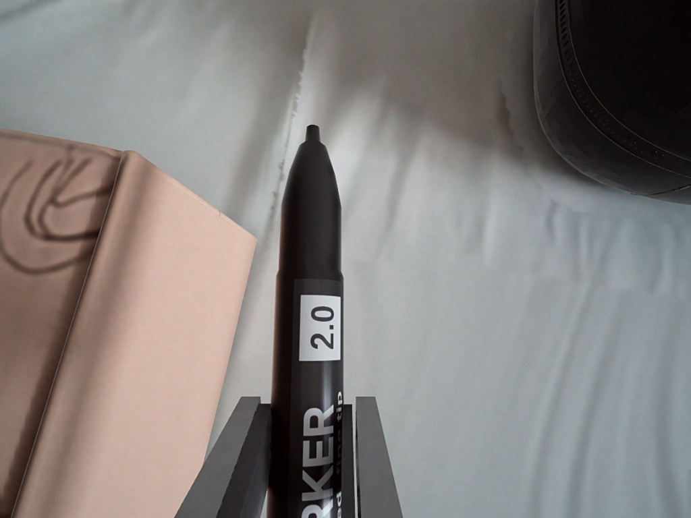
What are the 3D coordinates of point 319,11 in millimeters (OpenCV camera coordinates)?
(-16, -157, 242)

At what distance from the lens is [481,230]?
21.5 centimetres

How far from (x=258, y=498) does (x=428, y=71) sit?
23.7cm

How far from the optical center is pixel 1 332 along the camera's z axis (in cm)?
10.2

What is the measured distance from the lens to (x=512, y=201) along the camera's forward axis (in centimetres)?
21.7

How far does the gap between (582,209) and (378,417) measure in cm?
19.9

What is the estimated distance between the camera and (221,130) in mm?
229

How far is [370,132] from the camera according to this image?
0.23m

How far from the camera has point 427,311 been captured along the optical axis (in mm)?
207

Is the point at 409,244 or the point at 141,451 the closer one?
the point at 141,451

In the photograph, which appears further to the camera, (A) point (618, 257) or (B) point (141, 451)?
(A) point (618, 257)

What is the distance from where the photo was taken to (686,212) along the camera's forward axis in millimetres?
214

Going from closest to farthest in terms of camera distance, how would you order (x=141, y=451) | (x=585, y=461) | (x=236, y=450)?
(x=236, y=450) < (x=141, y=451) < (x=585, y=461)

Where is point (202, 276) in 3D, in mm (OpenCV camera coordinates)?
(-60, 7, 159)

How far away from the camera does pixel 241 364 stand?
8.05 inches

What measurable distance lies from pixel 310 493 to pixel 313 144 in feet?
0.23

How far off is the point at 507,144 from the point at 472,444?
0.548ft
